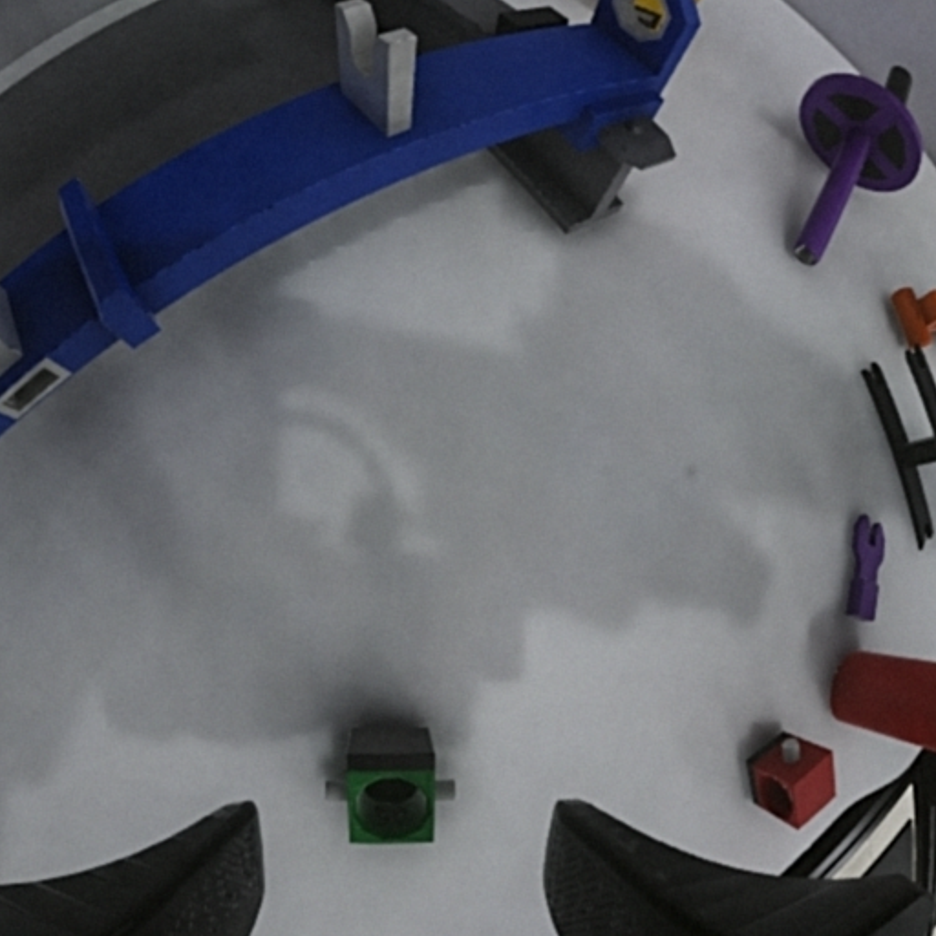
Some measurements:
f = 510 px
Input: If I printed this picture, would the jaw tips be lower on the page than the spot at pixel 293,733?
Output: yes
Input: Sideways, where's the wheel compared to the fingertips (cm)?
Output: 22.6 cm to the right
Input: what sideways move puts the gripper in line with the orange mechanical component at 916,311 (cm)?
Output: 24.8 cm to the right
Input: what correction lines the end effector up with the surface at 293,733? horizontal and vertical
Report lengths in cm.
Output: 3.2 cm to the left, then 0.4 cm up
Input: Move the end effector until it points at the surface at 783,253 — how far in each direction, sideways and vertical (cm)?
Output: 16.5 cm to the right, then 17.8 cm up
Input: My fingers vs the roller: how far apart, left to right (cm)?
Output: 16.6 cm to the right
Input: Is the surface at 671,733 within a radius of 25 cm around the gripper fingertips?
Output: yes
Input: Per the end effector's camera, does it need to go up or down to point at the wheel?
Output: up
